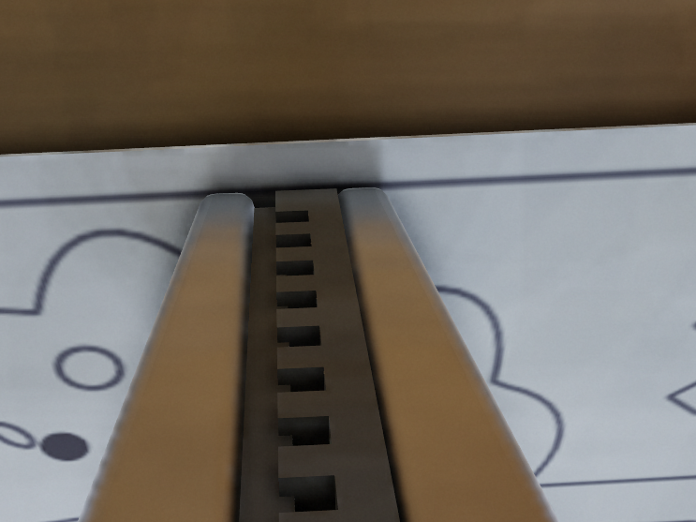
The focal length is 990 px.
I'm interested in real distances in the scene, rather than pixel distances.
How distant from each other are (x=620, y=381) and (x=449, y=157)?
1.17 inches

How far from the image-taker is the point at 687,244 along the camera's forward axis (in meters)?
0.073

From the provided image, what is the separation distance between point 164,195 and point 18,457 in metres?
0.033

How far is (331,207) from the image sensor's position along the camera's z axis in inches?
2.42

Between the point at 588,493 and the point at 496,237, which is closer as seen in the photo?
the point at 496,237

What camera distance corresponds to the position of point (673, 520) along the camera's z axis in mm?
101

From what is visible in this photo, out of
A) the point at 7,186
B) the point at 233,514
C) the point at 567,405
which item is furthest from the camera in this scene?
the point at 567,405

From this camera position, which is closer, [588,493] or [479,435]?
[479,435]

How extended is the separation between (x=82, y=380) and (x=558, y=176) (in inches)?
1.58

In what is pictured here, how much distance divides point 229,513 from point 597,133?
0.041m

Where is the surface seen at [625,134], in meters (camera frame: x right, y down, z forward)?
(0.018, -0.008, 0.065)

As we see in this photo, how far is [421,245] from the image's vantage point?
0.232ft

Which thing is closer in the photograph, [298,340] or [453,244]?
[298,340]

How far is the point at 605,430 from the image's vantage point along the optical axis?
0.291ft

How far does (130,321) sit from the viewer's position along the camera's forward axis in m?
0.074

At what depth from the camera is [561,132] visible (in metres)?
0.065

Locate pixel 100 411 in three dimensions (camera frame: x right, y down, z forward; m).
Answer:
(-0.021, 0.013, 0.082)

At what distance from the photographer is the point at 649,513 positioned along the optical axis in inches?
3.90

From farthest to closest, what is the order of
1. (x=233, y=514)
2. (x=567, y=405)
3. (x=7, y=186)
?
(x=567, y=405), (x=7, y=186), (x=233, y=514)

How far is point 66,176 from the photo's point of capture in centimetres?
6.4

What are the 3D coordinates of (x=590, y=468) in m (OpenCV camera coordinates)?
(0.023, 0.019, 0.093)

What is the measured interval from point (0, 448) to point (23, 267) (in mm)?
23
